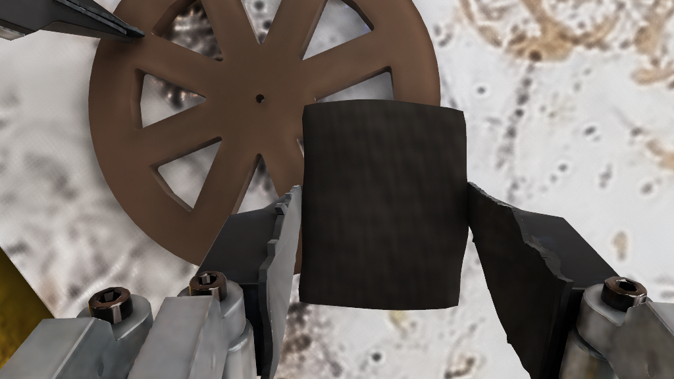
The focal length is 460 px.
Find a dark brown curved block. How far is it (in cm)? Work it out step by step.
Location: (379, 214)
Edges: (382, 309), (387, 100)
Span in pixels = sqrt((387 - 382)^2 + (309 - 100)^2) = 209 px
Actual span: about 5.7 cm
Distance = focal length * actual span / span in pixels = 460 * 5.7 / 209 = 12.5 cm
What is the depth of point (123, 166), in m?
0.17
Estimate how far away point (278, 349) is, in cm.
8.4
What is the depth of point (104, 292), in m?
0.07
